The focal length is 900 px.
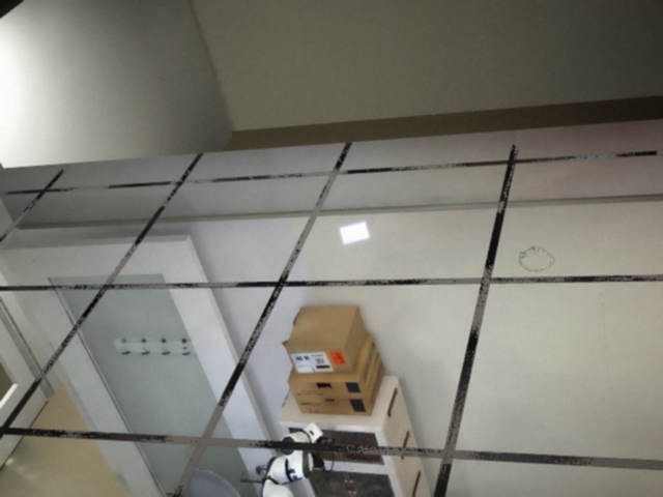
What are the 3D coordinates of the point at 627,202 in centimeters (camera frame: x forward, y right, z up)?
(310.9, 101.7, 15.9)

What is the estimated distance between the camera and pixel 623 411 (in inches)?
146.21

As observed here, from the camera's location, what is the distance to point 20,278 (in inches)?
156.80

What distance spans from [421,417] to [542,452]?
552 millimetres

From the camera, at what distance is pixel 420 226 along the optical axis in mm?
3413

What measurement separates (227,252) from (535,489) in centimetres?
179.5

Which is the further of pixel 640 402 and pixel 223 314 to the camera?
pixel 223 314

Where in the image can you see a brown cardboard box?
(353,390)

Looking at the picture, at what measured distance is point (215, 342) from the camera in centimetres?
391.3

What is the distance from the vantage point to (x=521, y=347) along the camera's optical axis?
3.648m

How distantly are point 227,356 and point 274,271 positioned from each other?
1.557 ft

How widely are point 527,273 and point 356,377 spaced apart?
796mm

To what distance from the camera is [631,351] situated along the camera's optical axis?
3509 mm

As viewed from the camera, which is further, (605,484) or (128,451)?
(128,451)

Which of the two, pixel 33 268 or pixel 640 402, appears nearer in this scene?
pixel 640 402

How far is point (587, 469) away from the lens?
398.1 cm

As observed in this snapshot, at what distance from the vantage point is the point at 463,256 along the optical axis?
3445 millimetres

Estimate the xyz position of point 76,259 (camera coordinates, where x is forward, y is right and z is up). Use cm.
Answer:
(381.9, -107.9, -4.6)
